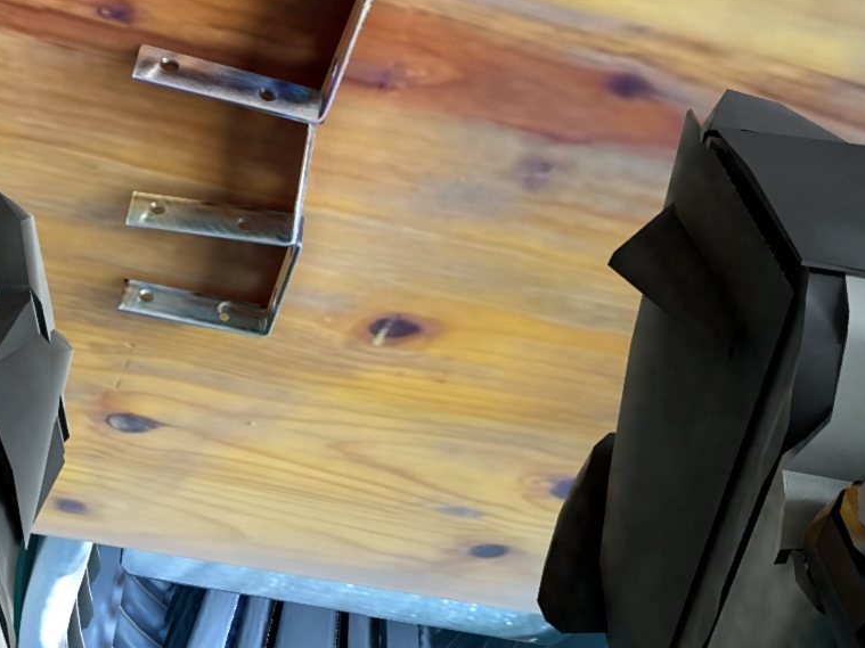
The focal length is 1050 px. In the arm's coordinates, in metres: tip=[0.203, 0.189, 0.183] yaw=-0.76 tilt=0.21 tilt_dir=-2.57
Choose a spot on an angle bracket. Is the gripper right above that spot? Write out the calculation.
Angle bracket: pixel (280, 222)
Spot straight below the gripper: above the image
Offset right in the image ≈ -0.030 m
Offset up in the image ≈ -0.197 m
Image right, in the arm's axes = (cos(yaw), sin(yaw)) = (cos(-0.76), sin(-0.76)) = (0.725, -0.689)
Image up, in the arm's axes = (-sin(yaw), cos(yaw)) = (0.689, 0.725)
Move = offset right * image right + offset up * image up = -0.030 * (0.725, -0.689) + (-0.197) * (0.689, 0.725) = (-0.157, -0.122) m
New position = tip + move = (0.203, 0.189) + (-0.157, -0.122) = (0.046, 0.067) m
Length of the move = sqrt((-0.157)^2 + (-0.122)^2) = 0.199 m
Lined up (within 0.02 m)? 0.199 >= 0.02, so no
